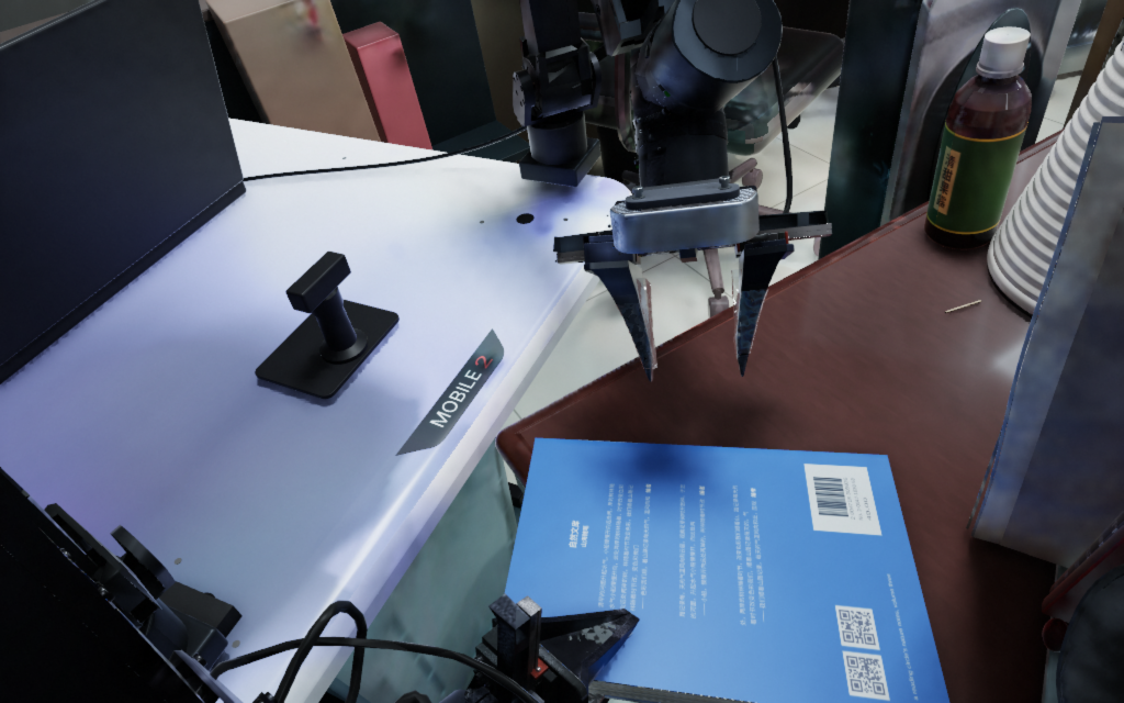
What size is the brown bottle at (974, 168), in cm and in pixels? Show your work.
Physical size ~ 14.0 cm
Edge pixels: (955, 249), (997, 79)
Size in pixels = sqrt((997 - 955)**2 + (249 - 79)**2) = 175 px
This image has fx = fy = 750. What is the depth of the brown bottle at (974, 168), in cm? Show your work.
Depth = focal length * physical size / size in pixels = 750 * 14.0 / 175 = 60.0 cm
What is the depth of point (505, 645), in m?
0.322
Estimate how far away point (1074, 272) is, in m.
0.256
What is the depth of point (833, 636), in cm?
39.6
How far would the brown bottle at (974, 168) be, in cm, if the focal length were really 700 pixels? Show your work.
Depth = focal length * physical size / size in pixels = 700 * 14.0 / 175 = 56.0 cm
